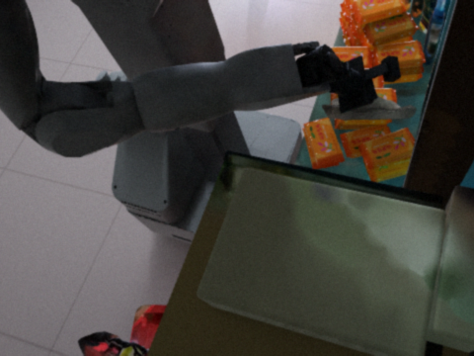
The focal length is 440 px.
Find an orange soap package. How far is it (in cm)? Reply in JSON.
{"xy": [318, 135], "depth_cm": 105.2}
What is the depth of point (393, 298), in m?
0.585
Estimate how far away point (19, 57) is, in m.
0.585
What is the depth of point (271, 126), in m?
1.573
